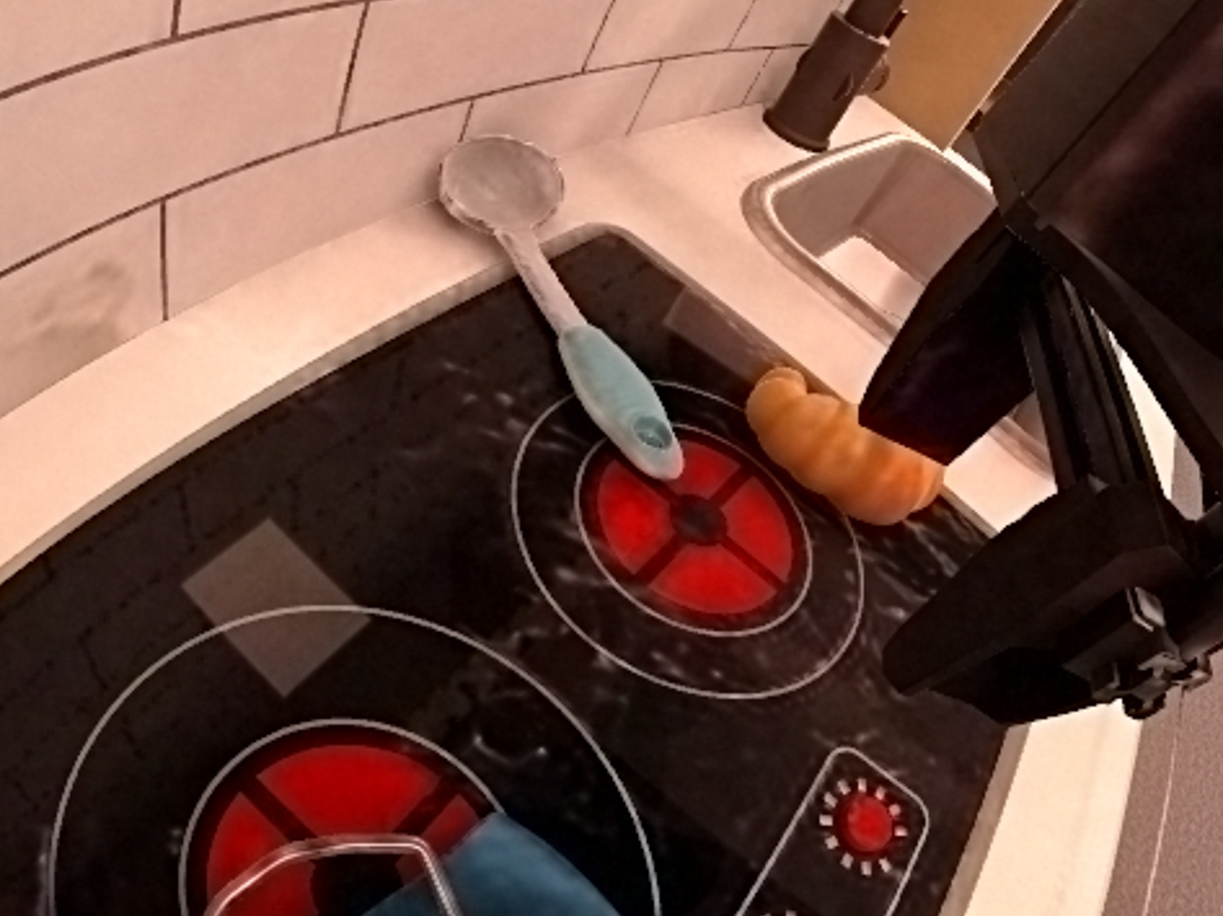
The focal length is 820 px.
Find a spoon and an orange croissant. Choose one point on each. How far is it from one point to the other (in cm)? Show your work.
Spoon: at (513, 205), depth ≈ 23.1 cm
Orange croissant: at (779, 404), depth ≈ 21.1 cm
Offset in the image plane ≈ 10.6 cm
Depth offset = 23.1 - 21.1 = 2.0 cm
Total distance = √(offset in the image plane² + depth offset²) = √(10.6² + 2.0²) = 10.8 cm
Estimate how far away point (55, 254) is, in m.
0.115
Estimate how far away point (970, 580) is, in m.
0.107
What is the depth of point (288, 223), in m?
0.175
